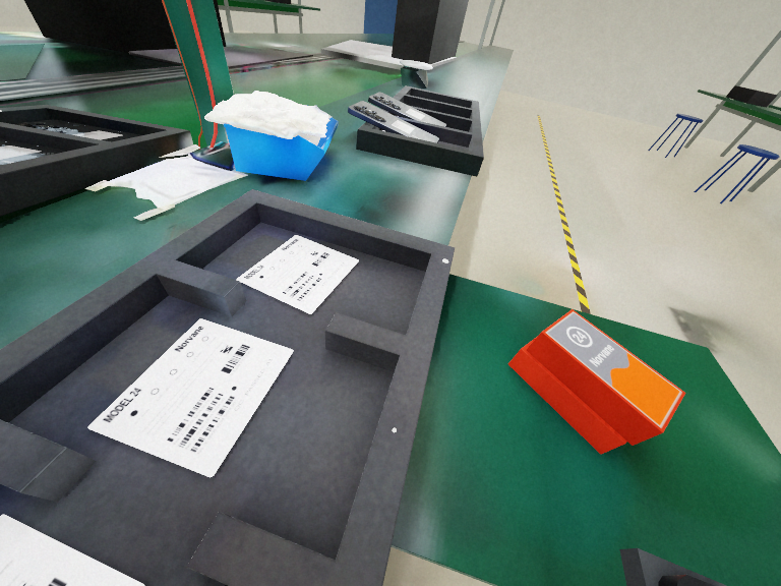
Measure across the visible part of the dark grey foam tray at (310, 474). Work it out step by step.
Physical size ≈ 21.9 cm
Opposite edges: (5, 346), (414, 433)
Apparent size = √((414 − 5)² + (433 − 346)²) = 418 px
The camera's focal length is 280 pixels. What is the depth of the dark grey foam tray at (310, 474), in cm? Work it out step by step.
Depth = focal length × physical size ÷ apparent size = 280 × 21.9 ÷ 418 = 14.7 cm
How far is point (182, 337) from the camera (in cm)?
18.6
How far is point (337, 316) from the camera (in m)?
0.192
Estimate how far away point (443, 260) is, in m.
0.254
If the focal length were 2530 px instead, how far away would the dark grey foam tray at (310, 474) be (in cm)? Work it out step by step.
Depth = focal length × physical size ÷ apparent size = 2530 × 21.9 ÷ 418 = 132.6 cm
